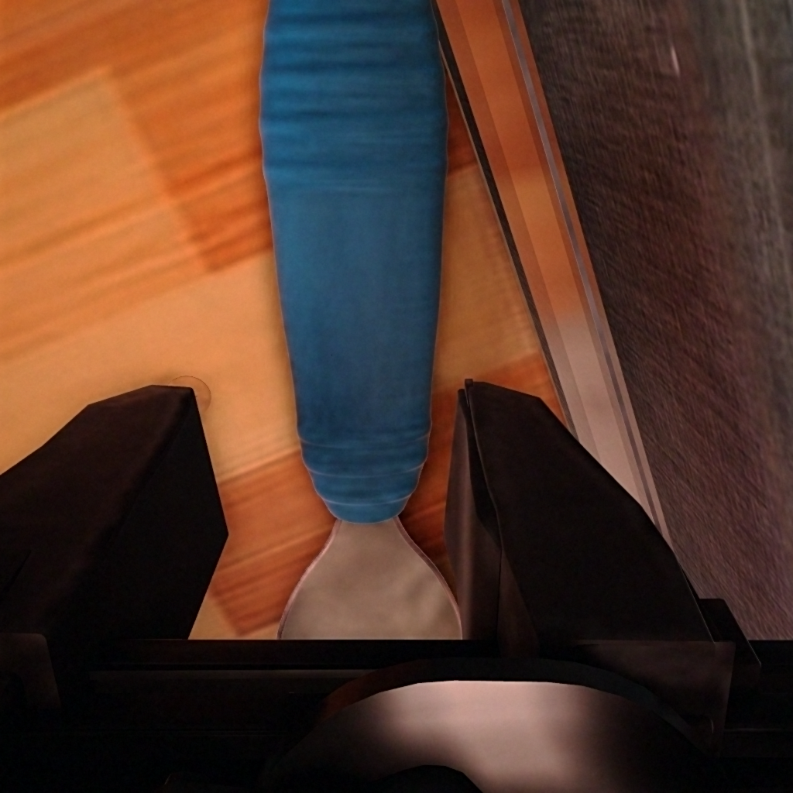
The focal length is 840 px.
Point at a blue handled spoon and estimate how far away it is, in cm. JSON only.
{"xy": [362, 216], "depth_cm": 10.4}
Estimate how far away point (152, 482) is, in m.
0.09
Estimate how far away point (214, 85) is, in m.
0.11
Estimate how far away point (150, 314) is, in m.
0.12
